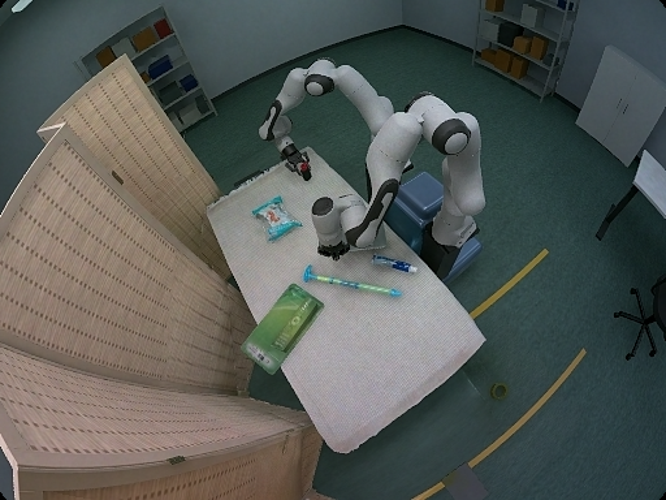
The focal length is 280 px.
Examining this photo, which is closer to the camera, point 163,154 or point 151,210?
point 163,154

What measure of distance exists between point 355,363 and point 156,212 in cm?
123.9

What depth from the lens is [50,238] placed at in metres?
0.467

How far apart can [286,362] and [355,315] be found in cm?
33.6

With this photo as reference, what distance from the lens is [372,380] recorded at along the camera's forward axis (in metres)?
0.977

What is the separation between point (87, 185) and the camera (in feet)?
1.842

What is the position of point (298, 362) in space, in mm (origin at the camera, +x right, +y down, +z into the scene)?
(-136, 443, 1052)

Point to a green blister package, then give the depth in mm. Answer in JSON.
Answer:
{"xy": [285, 330], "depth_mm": 1081}

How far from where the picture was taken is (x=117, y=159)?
980 millimetres

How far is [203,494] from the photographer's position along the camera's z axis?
369mm

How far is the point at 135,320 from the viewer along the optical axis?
0.794 m

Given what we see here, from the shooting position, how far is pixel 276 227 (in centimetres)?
132.3

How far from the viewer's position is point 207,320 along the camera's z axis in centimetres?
121.3

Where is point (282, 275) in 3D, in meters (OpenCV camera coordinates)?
(-0.224, 0.113, 1.251)

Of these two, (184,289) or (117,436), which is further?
(184,289)

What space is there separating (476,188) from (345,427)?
3.136 feet

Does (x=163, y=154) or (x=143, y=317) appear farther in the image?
(x=163, y=154)

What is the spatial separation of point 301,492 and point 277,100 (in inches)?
75.44
